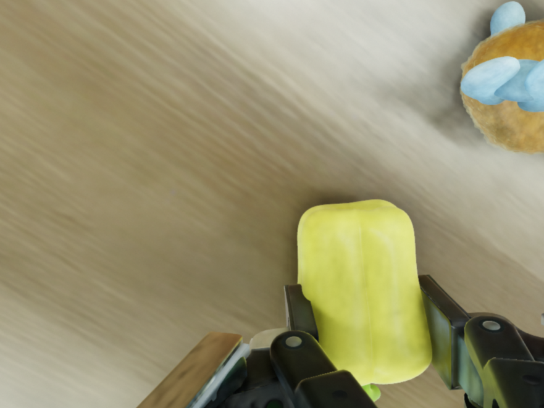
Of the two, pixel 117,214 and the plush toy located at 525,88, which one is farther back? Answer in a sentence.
Of the pair pixel 117,214 and the plush toy located at 525,88, the one farther out is pixel 117,214.
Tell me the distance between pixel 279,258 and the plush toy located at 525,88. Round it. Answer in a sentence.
Pixel 279,258 and the plush toy located at 525,88 sit about 4 inches from each other.
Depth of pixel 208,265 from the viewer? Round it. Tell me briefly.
Pixel 208,265 lies at roughly 7 inches from the camera.
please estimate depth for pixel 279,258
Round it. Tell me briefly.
The range from the camera to pixel 279,258 is 7 inches.
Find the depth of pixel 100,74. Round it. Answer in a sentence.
Relative to the camera, pixel 100,74 sits at a depth of 7 inches.
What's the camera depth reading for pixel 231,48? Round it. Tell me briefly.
Pixel 231,48 lies at roughly 7 inches from the camera.
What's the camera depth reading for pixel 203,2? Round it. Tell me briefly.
The distance from the camera to pixel 203,2 is 6 inches.
